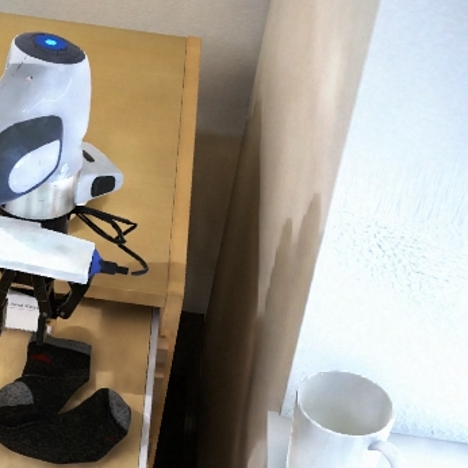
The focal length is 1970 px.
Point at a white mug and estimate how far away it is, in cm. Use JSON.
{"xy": [330, 407], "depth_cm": 187.7}
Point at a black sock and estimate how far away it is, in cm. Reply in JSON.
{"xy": [66, 437], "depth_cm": 200.2}
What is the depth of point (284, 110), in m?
2.34
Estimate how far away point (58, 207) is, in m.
1.92
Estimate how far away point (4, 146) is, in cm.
178.7
